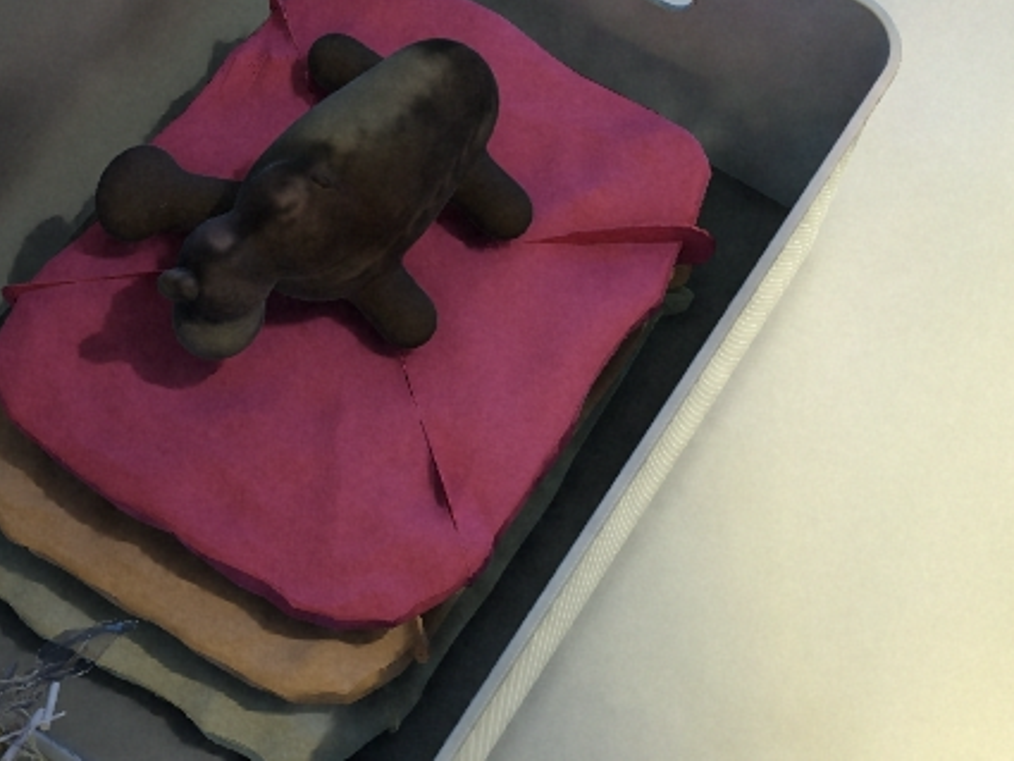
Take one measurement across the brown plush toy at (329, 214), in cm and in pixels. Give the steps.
Physical span ≈ 14.3 cm
Edge pixels: (172, 306), (498, 117)
Span in the image = √((498 - 172)² + (306 - 117)²) = 377 px
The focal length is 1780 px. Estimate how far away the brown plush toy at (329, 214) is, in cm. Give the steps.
Distance from the camera = focal length × physical span / span in the image = 1780 × 14.3 / 377 = 67.5 cm
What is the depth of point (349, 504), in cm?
64.7
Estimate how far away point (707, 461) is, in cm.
76.3
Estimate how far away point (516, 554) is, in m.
0.73
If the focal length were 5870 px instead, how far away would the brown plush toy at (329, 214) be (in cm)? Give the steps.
Distance from the camera = focal length × physical span / span in the image = 5870 × 14.3 / 377 = 222.7 cm
